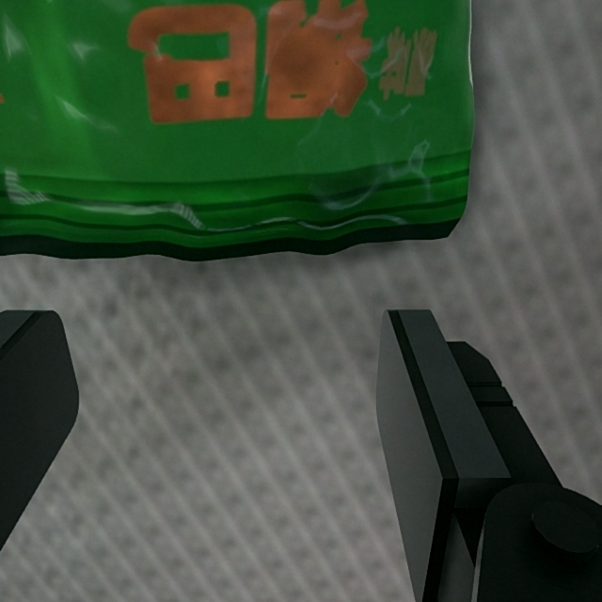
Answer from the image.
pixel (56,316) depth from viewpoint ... 3.3 inches
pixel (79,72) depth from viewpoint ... 3.1 inches
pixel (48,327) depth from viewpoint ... 3.2 inches
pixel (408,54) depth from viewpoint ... 3.4 inches
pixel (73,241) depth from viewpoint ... 3.5 inches
